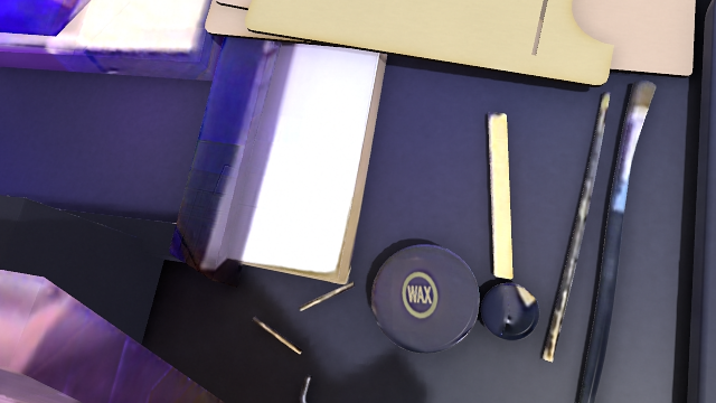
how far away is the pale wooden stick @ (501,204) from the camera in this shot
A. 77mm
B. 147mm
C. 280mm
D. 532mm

C

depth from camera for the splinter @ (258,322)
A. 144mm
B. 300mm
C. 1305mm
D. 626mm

B

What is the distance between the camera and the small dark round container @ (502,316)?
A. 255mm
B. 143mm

A

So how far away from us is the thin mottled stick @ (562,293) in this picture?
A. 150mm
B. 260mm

B

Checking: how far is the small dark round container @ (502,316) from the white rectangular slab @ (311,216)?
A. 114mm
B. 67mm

A

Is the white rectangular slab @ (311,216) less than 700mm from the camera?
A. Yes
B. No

A

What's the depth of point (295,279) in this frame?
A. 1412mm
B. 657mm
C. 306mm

C

